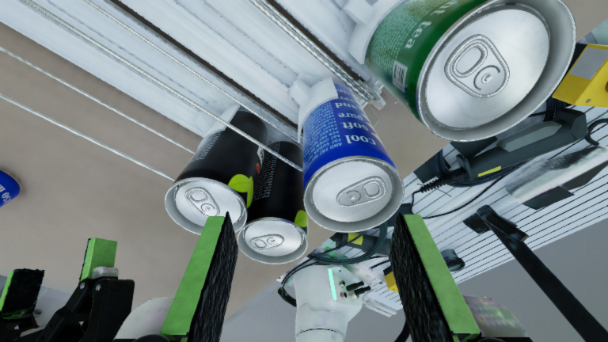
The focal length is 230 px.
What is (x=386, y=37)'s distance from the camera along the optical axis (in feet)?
0.403

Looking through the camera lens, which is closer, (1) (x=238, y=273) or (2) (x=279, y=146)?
(2) (x=279, y=146)

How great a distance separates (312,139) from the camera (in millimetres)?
140

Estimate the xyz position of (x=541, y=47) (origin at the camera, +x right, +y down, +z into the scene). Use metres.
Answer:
(0.085, -0.044, 0.082)

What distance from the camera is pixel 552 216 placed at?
0.557 m

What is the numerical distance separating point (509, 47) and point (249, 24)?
177mm

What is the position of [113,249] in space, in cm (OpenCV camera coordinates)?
(-19.2, 7.9, 23.0)

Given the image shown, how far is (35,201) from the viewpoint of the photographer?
0.321 metres

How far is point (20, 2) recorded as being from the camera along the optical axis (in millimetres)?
180

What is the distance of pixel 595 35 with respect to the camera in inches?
12.75

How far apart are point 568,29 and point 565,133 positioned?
44.4 centimetres

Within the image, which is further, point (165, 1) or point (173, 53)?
point (173, 53)

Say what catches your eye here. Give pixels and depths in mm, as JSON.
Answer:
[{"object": "enabling switch", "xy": [575, 121], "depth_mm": 360}, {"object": "tied cable coil", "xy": [327, 261], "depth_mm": 598}]

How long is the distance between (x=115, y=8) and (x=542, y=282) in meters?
0.681

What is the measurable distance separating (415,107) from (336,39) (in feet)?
0.427

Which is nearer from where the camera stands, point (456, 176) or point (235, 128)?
point (235, 128)

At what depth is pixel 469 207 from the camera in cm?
54.0

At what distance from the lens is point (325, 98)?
0.169 metres
